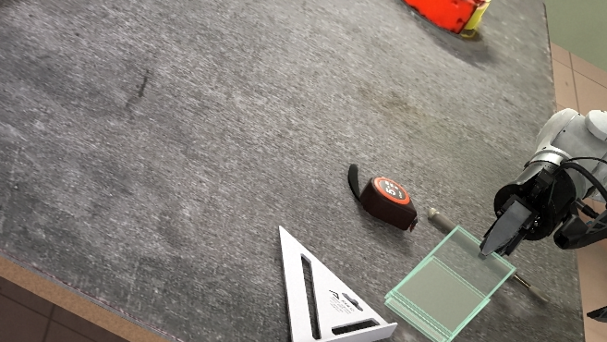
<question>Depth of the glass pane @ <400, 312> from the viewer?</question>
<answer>about 2.54m</answer>
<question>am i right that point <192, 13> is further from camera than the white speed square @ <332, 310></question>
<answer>yes</answer>
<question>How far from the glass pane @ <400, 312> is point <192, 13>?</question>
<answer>about 0.60m</answer>
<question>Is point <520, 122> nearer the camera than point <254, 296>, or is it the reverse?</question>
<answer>point <254, 296></answer>
